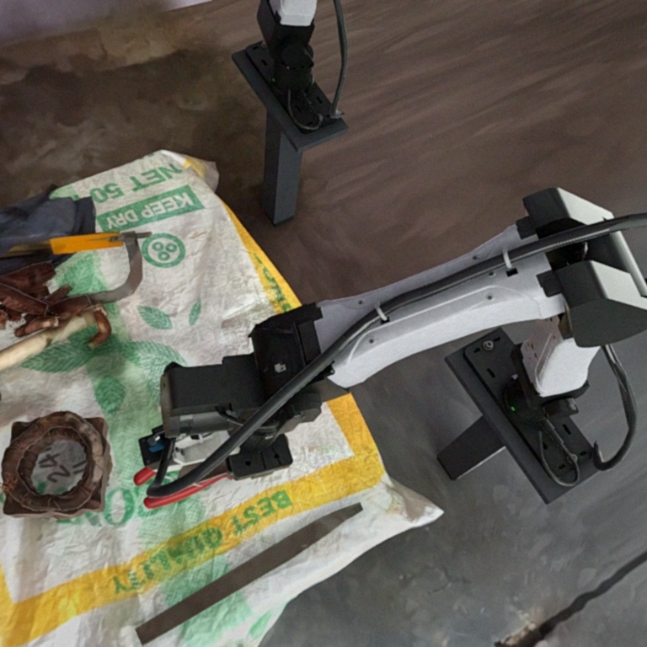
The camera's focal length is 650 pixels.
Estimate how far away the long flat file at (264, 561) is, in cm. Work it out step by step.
Real size ≈ 29.0 cm
Edges: (139, 638), (361, 504)
Apparent size = √((361 - 139)² + (638 - 504)²) = 259 px
Distance from the camera = focal length · real size / apparent size = 650 · 29.0 / 259 = 72.8 cm
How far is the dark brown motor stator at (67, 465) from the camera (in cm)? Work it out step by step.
Real size ≈ 12.4 cm
Edges: (1, 462), (111, 467)
Apparent size = √((111 - 1)² + (467 - 462)²) = 110 px
Distance from the camera = focal length · real size / apparent size = 650 · 12.4 / 110 = 73.3 cm
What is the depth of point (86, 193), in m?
0.985
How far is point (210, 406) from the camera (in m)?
0.548
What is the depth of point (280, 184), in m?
1.247
